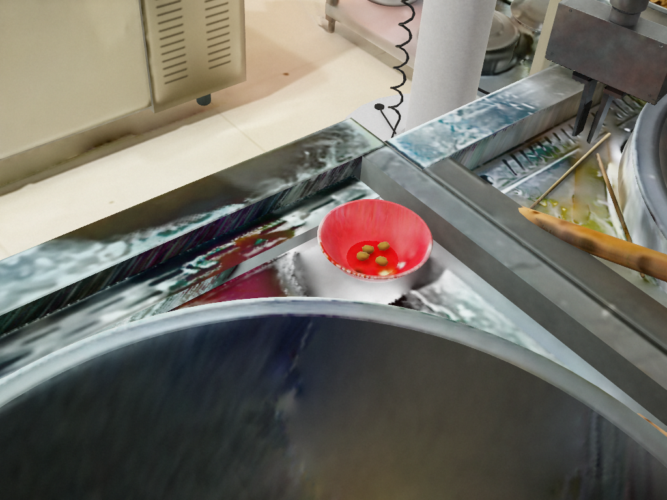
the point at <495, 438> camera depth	836 mm
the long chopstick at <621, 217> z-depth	1098 mm
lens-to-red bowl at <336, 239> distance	1017 mm
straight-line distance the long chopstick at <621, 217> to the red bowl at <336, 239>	409 mm
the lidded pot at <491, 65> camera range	2568 mm
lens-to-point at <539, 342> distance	928 mm
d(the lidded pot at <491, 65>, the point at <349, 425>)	1942 mm
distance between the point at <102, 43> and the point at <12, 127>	328 mm
